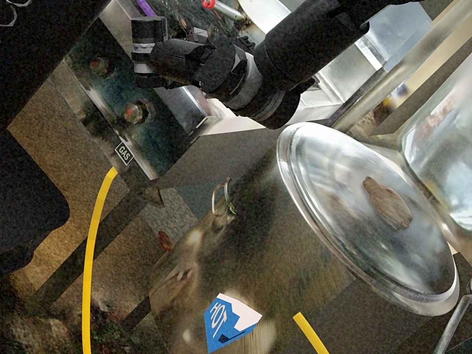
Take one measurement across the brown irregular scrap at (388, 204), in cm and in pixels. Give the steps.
Real span ≈ 14.5 cm
Opposite edges: (364, 180), (408, 224)
Span in pixels = √((408 - 364)² + (224 - 180)²) = 62 px
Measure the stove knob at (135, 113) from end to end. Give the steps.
Real span ≈ 7.3 cm
Opposite edges: (124, 117), (154, 108)
Span in pixels = √((154 - 124)² + (117 - 108)²) = 31 px
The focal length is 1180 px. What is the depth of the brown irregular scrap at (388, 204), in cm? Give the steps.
Depth = focal length · real span / span in pixels = 1180 · 14.5 / 62 = 276.0 cm
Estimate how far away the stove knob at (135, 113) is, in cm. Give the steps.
Depth = focal length · real span / span in pixels = 1180 · 7.3 / 31 = 277.9 cm
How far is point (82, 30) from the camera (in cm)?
224.3
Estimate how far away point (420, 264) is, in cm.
267.3
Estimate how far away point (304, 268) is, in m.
2.556
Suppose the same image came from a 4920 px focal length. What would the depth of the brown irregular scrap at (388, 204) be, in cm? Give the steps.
Depth = focal length · real span / span in pixels = 4920 · 14.5 / 62 = 1150.6 cm
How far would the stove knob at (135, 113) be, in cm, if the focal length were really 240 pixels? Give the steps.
Depth = focal length · real span / span in pixels = 240 · 7.3 / 31 = 56.5 cm
